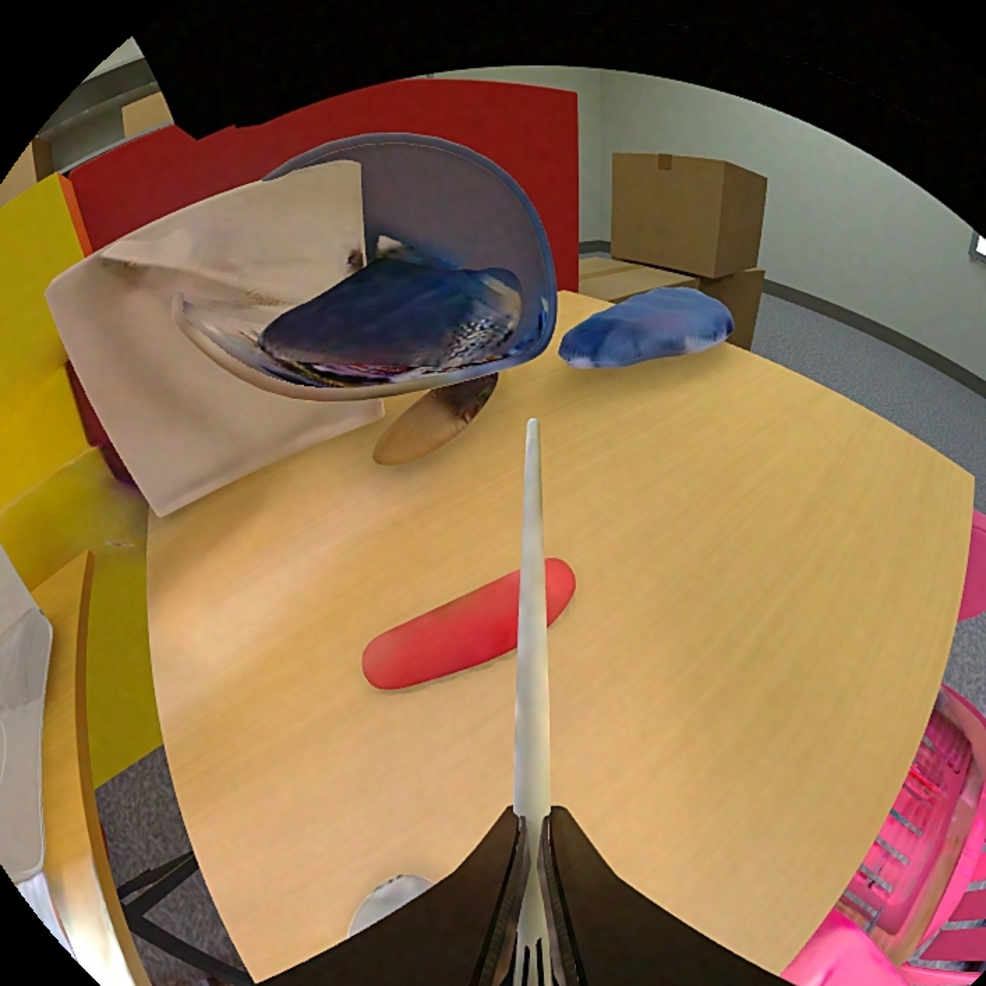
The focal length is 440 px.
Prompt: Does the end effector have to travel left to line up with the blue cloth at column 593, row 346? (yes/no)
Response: no

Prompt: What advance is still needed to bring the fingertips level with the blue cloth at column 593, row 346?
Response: Estimated 10.0 inches.

